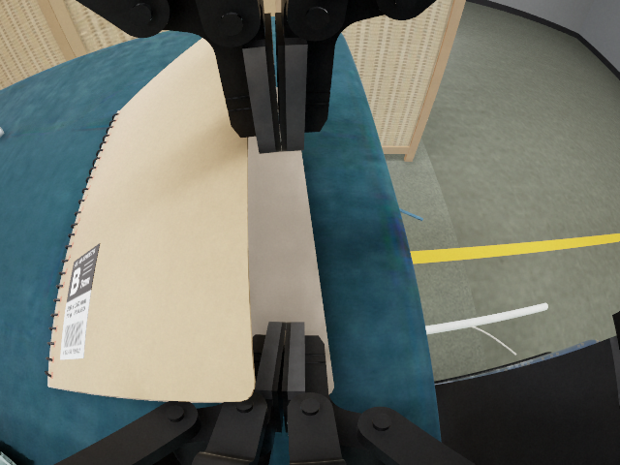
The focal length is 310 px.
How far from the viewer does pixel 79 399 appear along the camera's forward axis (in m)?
0.117

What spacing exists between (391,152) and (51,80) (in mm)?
1081

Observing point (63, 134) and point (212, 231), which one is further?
point (63, 134)

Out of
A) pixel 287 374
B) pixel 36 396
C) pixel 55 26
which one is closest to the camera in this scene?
pixel 287 374

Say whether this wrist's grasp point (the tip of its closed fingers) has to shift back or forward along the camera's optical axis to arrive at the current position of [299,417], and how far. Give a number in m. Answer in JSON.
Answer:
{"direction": "back", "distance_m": 0.042}

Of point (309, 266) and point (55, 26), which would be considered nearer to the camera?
point (309, 266)

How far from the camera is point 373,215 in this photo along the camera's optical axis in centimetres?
17.4

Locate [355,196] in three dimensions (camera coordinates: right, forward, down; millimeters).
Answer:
(26, 181, -21)

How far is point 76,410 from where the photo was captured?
114 millimetres

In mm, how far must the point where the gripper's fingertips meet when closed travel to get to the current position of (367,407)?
49

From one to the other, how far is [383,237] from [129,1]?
153mm

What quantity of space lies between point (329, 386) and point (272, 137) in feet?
0.329

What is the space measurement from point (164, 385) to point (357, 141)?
0.182 meters

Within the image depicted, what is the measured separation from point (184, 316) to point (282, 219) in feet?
0.310

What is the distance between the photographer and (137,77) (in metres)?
0.256

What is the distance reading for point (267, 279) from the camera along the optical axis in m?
0.146

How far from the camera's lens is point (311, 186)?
184 millimetres

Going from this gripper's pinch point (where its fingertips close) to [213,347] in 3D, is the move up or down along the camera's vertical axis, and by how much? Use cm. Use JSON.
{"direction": "up", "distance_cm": 1.9}

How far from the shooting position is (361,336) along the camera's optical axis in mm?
141

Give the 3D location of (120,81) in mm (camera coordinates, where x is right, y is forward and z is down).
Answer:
(-193, 254, -153)

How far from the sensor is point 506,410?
0.239 metres

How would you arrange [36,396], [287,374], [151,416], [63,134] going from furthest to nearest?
[63,134]
[36,396]
[287,374]
[151,416]

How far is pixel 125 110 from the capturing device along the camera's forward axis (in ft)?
0.652

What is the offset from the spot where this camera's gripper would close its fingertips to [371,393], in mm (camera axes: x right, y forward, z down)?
(36, 15, 28)

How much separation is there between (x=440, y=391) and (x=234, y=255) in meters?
0.459

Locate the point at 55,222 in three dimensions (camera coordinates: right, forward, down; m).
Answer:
(-0.179, 0.170, -0.007)
